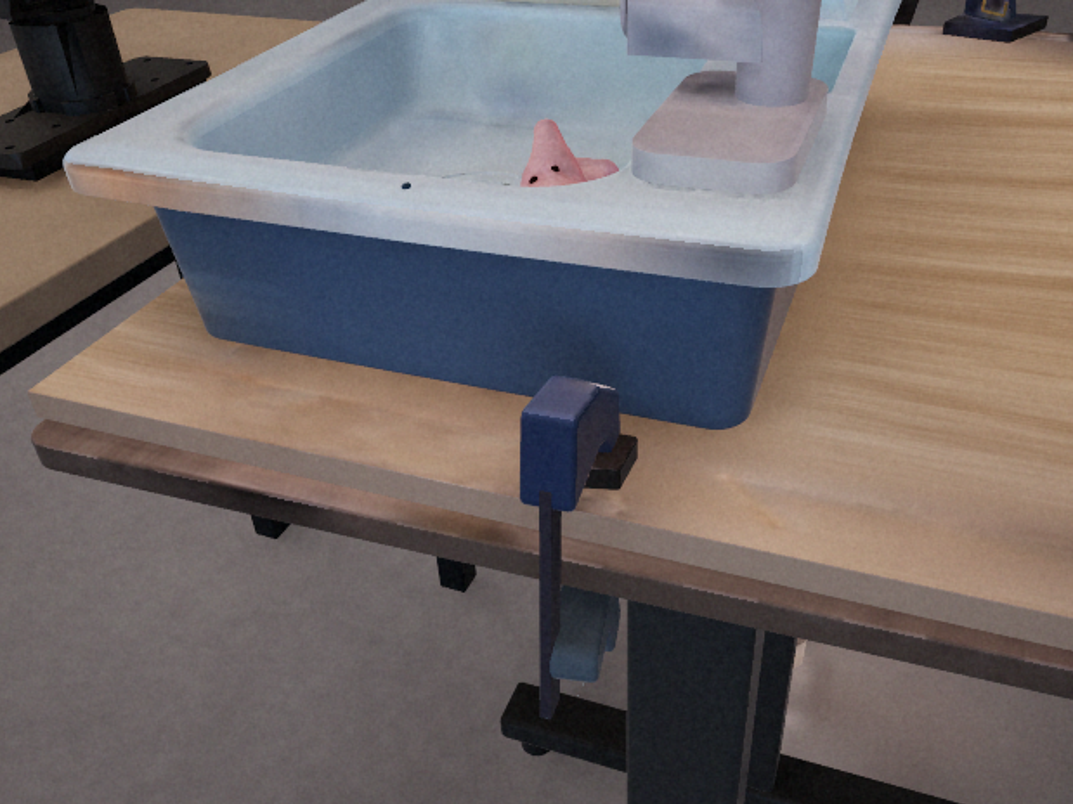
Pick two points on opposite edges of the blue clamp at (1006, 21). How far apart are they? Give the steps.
Physical size: about 7.3 cm
Endpoints: (945, 21), (1046, 21)
Size in pixels = 1046 - 945 = 101 px
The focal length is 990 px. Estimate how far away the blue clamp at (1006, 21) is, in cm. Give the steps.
Depth = focal length * physical size / size in pixels = 990 * 7.3 / 101 = 71.6 cm
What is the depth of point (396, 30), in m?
0.51
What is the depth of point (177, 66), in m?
0.76
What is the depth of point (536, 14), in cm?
50.0
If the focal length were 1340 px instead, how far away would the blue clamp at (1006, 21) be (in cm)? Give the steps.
Depth = focal length * physical size / size in pixels = 1340 * 7.3 / 101 = 96.9 cm
